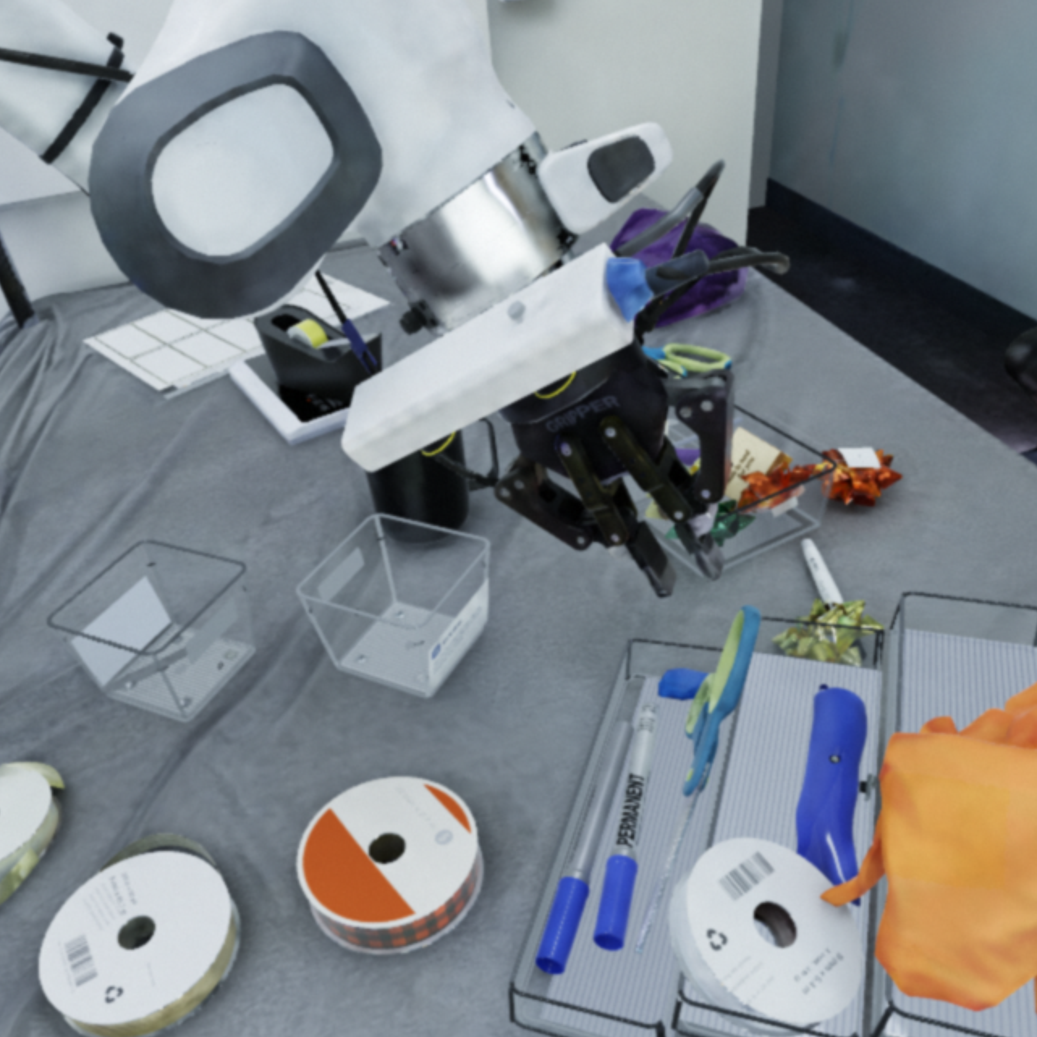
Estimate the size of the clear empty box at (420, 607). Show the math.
Physical span ≈ 12.7 cm
Opposite edges: (309, 574), (483, 626)
Span in the image = √((483 − 309)² + (626 − 574)²) = 182 px
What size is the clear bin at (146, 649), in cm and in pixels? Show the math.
Physical span ≈ 13.1 cm
Opposite edges: (98, 685), (244, 564)
Span in the image = √((244 − 98)² + (685 − 564)²) = 190 px
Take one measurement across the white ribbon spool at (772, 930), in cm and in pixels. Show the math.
Physical span ≈ 8.5 cm
Opposite edges: (670, 905), (863, 954)
Span in the image = √((863 − 670)² + (954 − 905)²) = 199 px
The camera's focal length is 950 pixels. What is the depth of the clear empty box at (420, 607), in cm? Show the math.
Distance from the camera = focal length × physical span / span in the image = 950 × 12.7 / 182 = 66.3 cm
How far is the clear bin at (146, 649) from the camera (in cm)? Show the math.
Distance from the camera = focal length × physical span / span in the image = 950 × 13.1 / 190 = 65.5 cm
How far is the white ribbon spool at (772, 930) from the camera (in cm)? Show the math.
Distance from the camera = focal length × physical span / span in the image = 950 × 8.5 / 199 = 40.6 cm
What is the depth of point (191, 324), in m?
1.192
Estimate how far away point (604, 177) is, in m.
0.409
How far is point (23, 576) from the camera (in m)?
0.810
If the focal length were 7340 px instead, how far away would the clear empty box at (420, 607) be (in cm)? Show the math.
Distance from the camera = focal length × physical span / span in the image = 7340 × 12.7 / 182 = 512.2 cm
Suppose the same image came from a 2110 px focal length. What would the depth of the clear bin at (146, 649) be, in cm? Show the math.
Distance from the camera = focal length × physical span / span in the image = 2110 × 13.1 / 190 = 145.5 cm
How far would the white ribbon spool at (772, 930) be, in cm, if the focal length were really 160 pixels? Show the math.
Distance from the camera = focal length × physical span / span in the image = 160 × 8.5 / 199 = 6.8 cm
